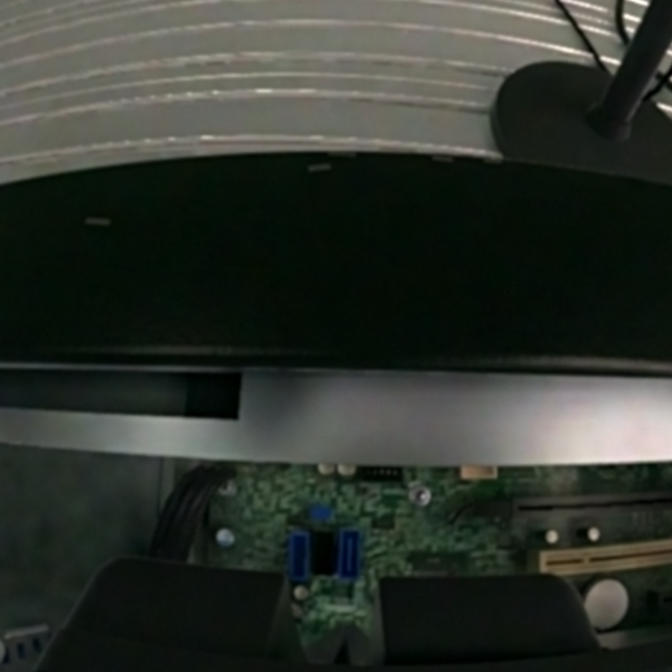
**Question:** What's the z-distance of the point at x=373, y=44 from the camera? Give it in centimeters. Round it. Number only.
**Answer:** 30

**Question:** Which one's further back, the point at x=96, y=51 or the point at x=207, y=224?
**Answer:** point at x=96, y=51

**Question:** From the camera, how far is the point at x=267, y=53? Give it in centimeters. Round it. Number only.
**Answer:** 30

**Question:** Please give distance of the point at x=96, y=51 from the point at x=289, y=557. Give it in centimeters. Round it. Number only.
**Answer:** 37

